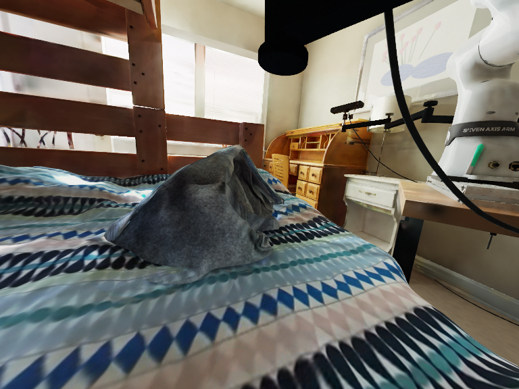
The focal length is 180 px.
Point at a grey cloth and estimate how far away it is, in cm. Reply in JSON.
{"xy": [222, 192], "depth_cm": 33.7}
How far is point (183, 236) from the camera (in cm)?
32.3
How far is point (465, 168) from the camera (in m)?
0.458
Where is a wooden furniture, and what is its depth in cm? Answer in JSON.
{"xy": [335, 128], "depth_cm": 185.8}
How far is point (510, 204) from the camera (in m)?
0.311
